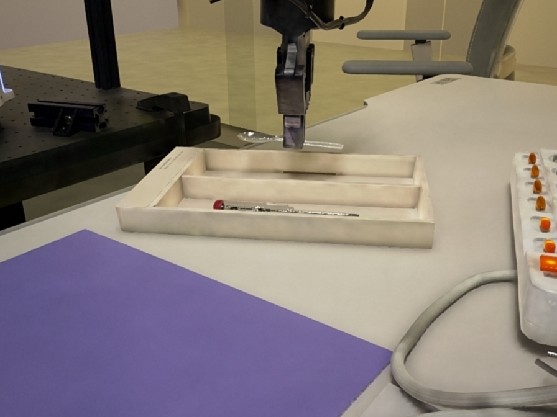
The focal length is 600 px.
Q1. Tell me the distance between the camera and the chair at pixel (488, 31).
A. 5.22 m
B. 2.65 m
C. 3.72 m
D. 1.89 m
A1. D. 1.89 m

Q2. Along the viewing direction, how far away is the surface at (345, 299)?
A. 0.46 m
B. 0.25 m
C. 1.46 m
D. 0.81 m
A2. A. 0.46 m

Q3. How far is the surface at (257, 218) from where the picture was taken?
A. 0.54 m
B. 0.25 m
C. 2.60 m
D. 1.18 m
A3. A. 0.54 m

Q4. Give the depth of the tray at pixel (262, 174) relative to the camera.
A. 0.25 m
B. 0.42 m
C. 0.71 m
D. 1.19 m
A4. C. 0.71 m

